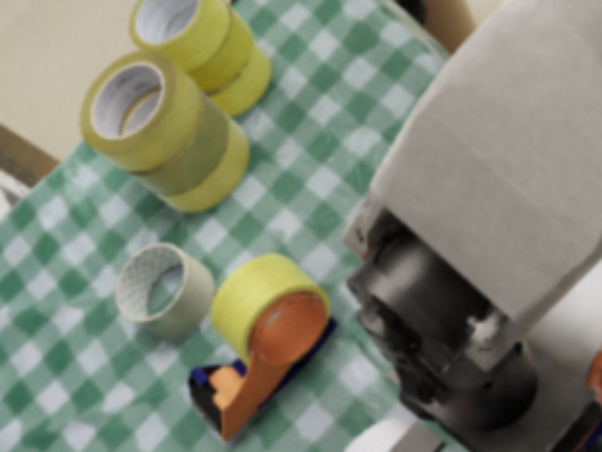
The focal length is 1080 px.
Prompt: Estimate the distance between the camera and point 423,229. Measure in centimetres. Roughly is fine.
Response: 44

Prompt: Which is nearer to us in this shot, point 499,167 or the thick tape roll at 104,132?
Response: point 499,167

Prompt: depth from camera for the white empty core at 203,290
Measure in centimetres. Roughly is fine.
Response: 107

